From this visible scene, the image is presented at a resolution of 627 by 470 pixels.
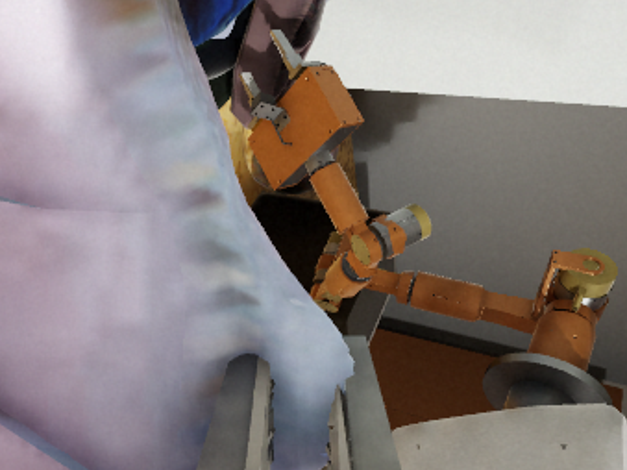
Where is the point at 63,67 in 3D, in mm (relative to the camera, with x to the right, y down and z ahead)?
(-33, -22, 74)

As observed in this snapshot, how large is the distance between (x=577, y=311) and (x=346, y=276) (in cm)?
34.3

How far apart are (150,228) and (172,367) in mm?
22

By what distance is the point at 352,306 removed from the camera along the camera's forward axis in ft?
6.590

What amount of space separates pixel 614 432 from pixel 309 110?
492mm

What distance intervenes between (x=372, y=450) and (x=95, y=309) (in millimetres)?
45

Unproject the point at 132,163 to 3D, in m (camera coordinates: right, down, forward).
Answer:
(-0.026, -0.010, 0.081)

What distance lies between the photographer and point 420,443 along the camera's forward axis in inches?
26.51

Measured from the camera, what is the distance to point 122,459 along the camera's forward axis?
0.286ft

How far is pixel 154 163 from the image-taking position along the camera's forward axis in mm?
83

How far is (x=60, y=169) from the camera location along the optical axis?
0.261ft

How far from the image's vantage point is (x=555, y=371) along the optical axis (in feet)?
2.335

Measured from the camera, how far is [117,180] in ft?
0.265

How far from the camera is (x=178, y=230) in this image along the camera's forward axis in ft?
0.280

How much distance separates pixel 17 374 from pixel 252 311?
37mm

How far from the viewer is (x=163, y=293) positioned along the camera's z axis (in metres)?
0.084

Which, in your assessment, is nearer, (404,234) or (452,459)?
(452,459)

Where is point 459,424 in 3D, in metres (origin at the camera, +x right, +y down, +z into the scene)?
(0.179, 0.233, 0.682)

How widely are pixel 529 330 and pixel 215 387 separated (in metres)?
0.939
